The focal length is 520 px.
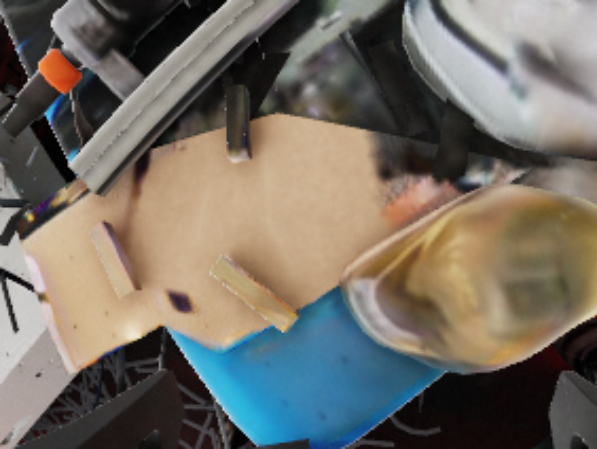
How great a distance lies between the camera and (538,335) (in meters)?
0.199

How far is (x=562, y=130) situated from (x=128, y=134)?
22.7 centimetres

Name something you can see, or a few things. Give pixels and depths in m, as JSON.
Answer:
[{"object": "beige cardboard sheet", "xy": [269, 217], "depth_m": 0.266}]

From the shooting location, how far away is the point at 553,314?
0.632 feet

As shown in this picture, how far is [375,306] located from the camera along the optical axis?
0.758 ft

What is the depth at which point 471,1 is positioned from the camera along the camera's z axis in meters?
0.222

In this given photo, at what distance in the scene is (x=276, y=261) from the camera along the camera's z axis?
10.31 inches

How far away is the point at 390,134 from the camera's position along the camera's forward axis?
268 mm

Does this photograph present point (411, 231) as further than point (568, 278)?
Yes

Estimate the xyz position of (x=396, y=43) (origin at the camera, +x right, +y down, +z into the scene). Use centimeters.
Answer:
(5.4, -10.3, 27.7)

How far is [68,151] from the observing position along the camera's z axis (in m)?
0.299

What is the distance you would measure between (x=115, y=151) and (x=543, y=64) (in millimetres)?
222

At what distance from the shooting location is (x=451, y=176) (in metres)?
0.253

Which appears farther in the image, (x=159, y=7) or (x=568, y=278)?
(x=159, y=7)

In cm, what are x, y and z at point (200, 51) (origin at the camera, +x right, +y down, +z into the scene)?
(-5.5, -9.2, 26.7)

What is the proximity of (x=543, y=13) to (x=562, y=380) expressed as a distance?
18.7 centimetres

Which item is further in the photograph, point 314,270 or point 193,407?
point 193,407

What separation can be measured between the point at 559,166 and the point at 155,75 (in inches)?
8.79
